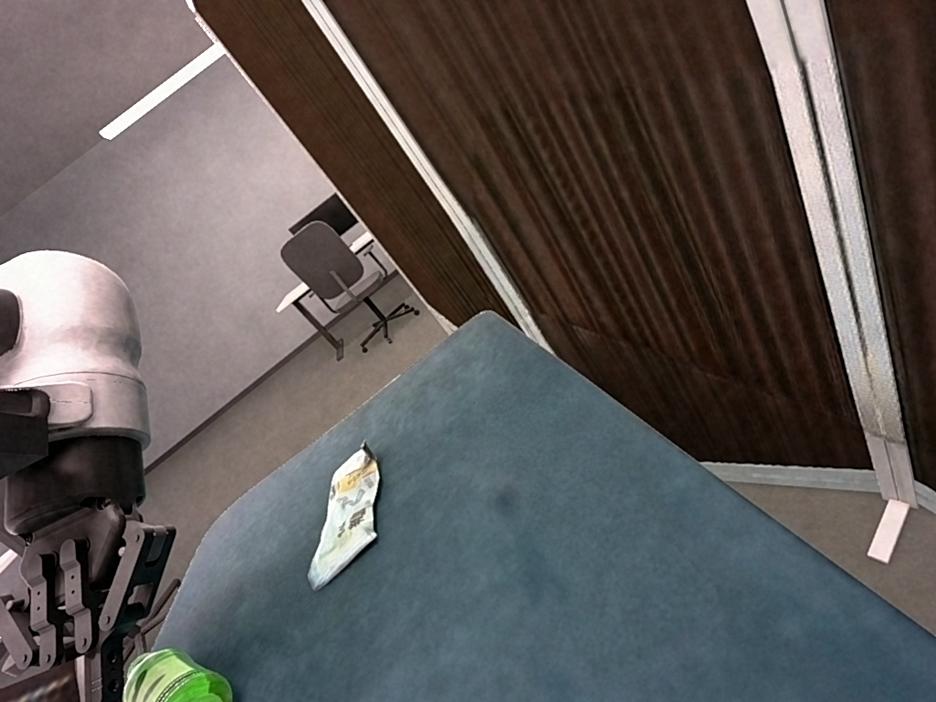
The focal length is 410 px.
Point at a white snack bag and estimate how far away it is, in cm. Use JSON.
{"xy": [350, 509], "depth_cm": 52.8}
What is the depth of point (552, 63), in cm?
58.1
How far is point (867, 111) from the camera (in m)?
0.45
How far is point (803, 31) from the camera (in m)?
0.44
